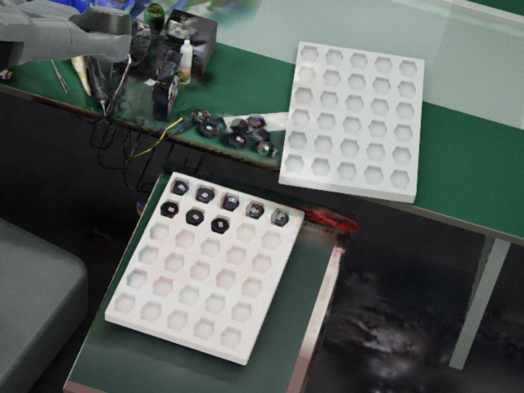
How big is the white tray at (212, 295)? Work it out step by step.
Physical size ≈ 35.1 cm
Opposite edges: (140, 240), (274, 293)
Size in pixels = sqrt((274 - 140)^2 + (293 - 240)^2) = 144 px
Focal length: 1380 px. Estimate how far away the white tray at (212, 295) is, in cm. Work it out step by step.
Distance = focal length * physical size / size in pixels = 1380 * 35.1 / 144 = 336.4 cm
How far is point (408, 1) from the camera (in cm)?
382.4
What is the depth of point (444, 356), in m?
3.987
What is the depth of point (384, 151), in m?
3.431
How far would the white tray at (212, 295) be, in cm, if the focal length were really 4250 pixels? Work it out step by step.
Distance = focal length * physical size / size in pixels = 4250 * 35.1 / 144 = 1035.9 cm
